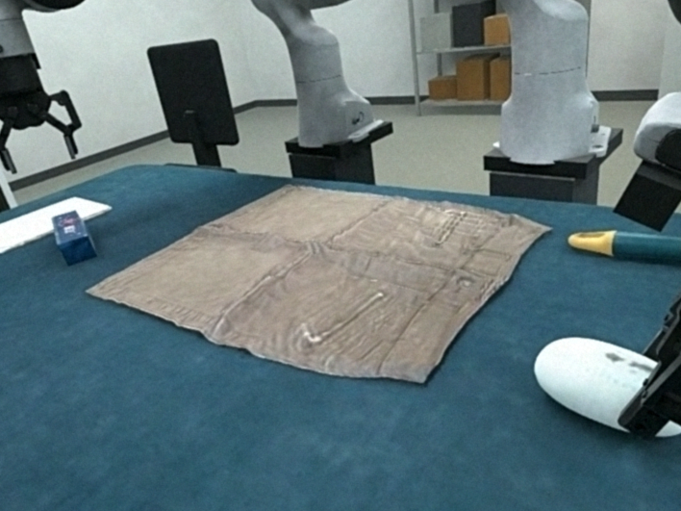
How far back from the lens is the lint roller at (659, 248), in inches? Return JSON. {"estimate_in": 22.4}
Tell me the distance from the viewpoint to the office chair at (191, 76). I need it in inches. Return JSON. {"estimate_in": 76.2}
Which is nearer to us in this shot, the white rectangular slab at (21, 231) or the long blue box at (79, 242)? Return JSON. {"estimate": "long blue box"}
